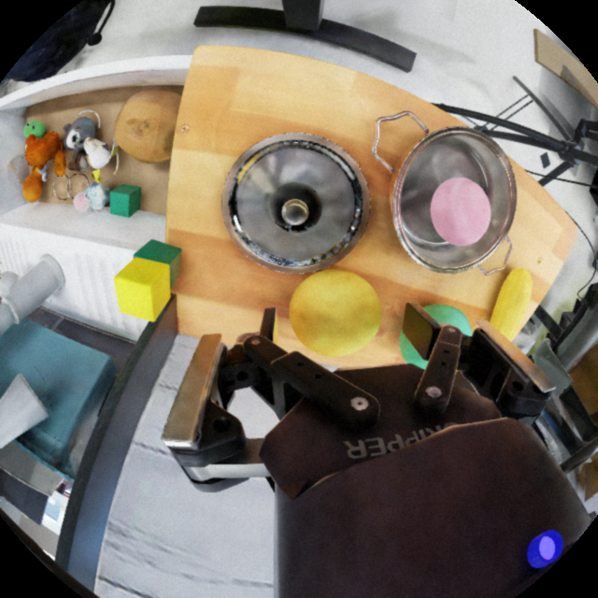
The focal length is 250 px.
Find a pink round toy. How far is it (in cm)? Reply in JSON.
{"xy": [461, 207], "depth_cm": 11.3}
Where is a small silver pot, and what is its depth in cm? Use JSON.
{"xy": [427, 168], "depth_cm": 14.3}
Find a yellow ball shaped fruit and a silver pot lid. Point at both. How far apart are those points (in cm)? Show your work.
Yellow ball shaped fruit: pixel (346, 301), depth ≈ 15.0 cm
Silver pot lid: pixel (287, 225), depth ≈ 16.7 cm
Gap across the image ≈ 6.3 cm
Depth gap = 16.7 - 15.0 = 1.7 cm
Straight-line distance = sqrt(gap across the image^2 + depth gap^2) = sqrt(6.3^2 + 1.7^2) = 6.5 cm
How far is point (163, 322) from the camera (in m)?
0.185
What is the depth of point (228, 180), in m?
0.149
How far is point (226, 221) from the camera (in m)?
0.166
